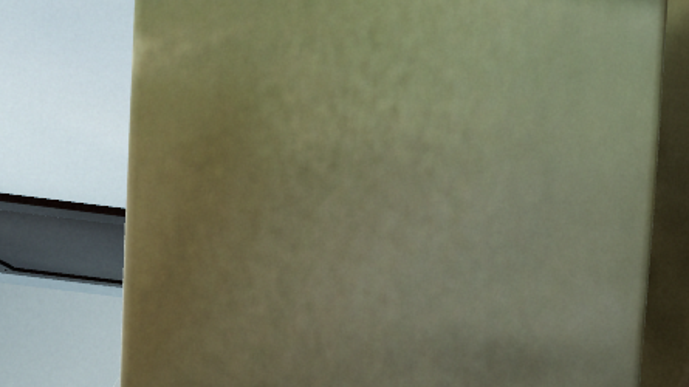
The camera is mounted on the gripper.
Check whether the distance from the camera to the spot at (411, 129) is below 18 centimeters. Yes
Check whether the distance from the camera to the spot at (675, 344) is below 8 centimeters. No
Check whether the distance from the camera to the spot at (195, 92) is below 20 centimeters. Yes
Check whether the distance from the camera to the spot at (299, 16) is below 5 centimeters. No
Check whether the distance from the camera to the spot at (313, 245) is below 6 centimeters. No
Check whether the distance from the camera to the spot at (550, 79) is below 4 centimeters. No
